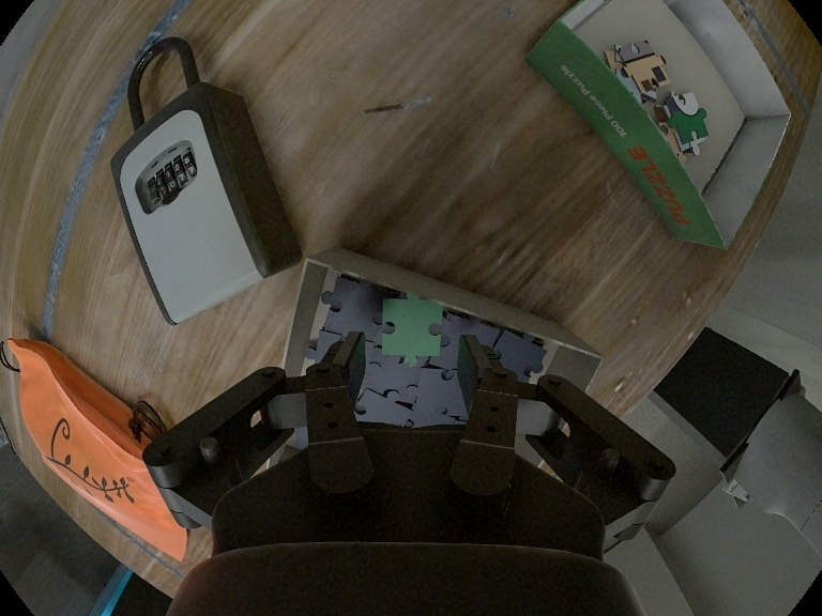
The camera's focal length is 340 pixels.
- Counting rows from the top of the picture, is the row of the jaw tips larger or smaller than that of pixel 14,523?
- Smaller.
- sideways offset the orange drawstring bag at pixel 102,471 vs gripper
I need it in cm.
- 30.8 centimeters to the left.
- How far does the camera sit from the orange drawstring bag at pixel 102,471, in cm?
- 20.4 centimeters.
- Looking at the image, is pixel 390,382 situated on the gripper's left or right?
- Left.
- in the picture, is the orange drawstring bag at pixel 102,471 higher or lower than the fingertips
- Lower.
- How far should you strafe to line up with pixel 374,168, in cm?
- 2.1 centimeters to the left.
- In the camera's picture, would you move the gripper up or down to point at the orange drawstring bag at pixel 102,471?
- Down.
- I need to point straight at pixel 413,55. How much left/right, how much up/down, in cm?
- 0.1 centimeters to the right, 15.9 centimeters up.
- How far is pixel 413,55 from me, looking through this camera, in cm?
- 15.4 centimeters.
